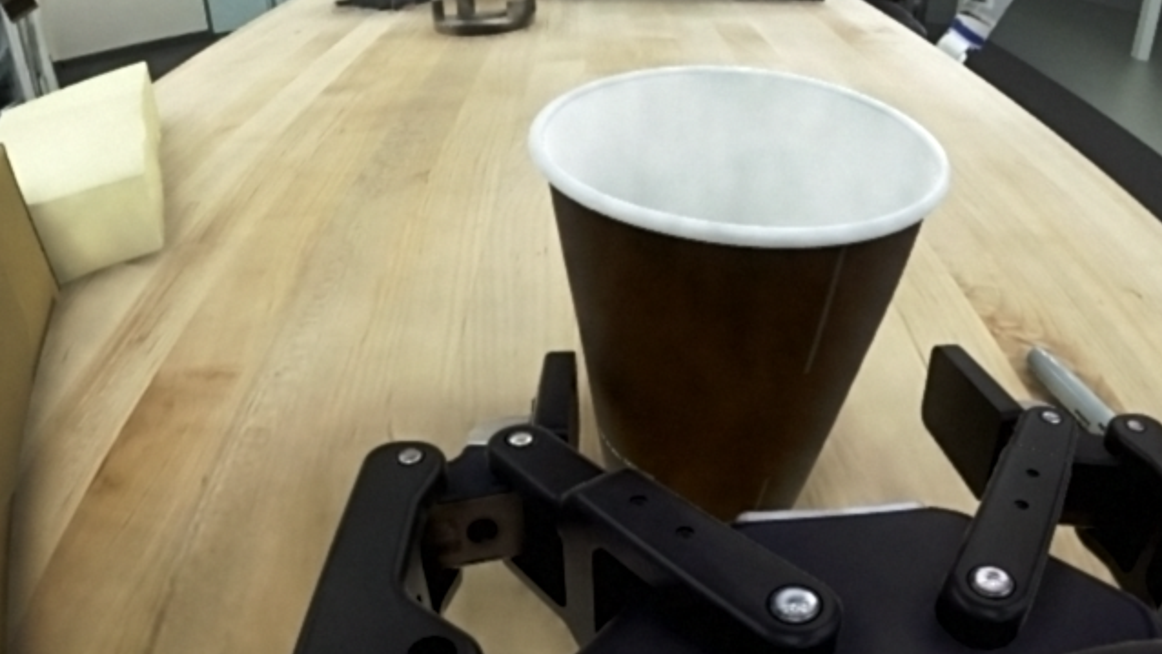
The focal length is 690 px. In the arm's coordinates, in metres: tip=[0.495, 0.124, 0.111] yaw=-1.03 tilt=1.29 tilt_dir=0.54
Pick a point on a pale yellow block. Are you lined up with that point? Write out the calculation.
Pale yellow block: pixel (101, 223)
Where the gripper would land if it went straight down: (734, 459)
Error right in the picture ≈ -0.295 m
Error up in the picture ≈ 0.117 m
Picture right, in the arm's axes = (cos(yaw), sin(yaw)) = (cos(-1.03), sin(-1.03)) = (0.515, -0.857)
Picture up, in the arm's axes = (-sin(yaw), cos(yaw)) = (0.857, 0.515)
Move = error right × picture right + error up × picture up = -0.295 × (0.515, -0.857) + 0.117 × (0.857, 0.515) = (-0.052, 0.313) m
New position = tip + move = (0.495, 0.124) + (-0.052, 0.313) = (0.443, 0.437) m
Length of the move = √((-0.052)² + 0.313²) = 0.317 m
Lined up (within 0.02 m)? 0.317 ≥ 0.02, so no
